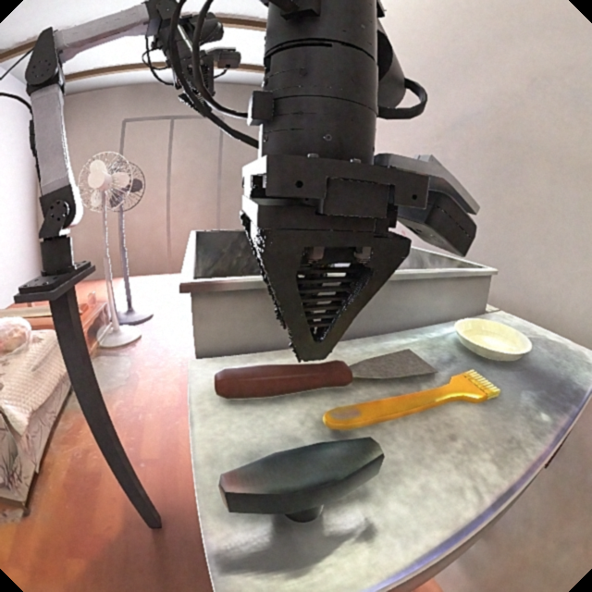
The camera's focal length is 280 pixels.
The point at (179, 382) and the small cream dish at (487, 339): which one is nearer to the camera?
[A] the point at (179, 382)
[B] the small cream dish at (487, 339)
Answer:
[B] the small cream dish at (487, 339)
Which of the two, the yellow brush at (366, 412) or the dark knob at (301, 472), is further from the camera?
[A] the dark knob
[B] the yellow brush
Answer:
[B] the yellow brush
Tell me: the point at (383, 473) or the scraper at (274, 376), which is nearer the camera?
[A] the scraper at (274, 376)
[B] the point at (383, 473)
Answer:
[B] the point at (383, 473)
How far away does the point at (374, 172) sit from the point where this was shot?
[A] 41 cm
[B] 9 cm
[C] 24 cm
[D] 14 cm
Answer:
[B] 9 cm
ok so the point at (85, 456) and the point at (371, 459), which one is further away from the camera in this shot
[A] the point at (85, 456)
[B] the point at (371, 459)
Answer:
[A] the point at (85, 456)
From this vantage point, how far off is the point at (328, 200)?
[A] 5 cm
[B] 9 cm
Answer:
[B] 9 cm
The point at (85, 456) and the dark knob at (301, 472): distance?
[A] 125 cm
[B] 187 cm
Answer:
[A] 125 cm
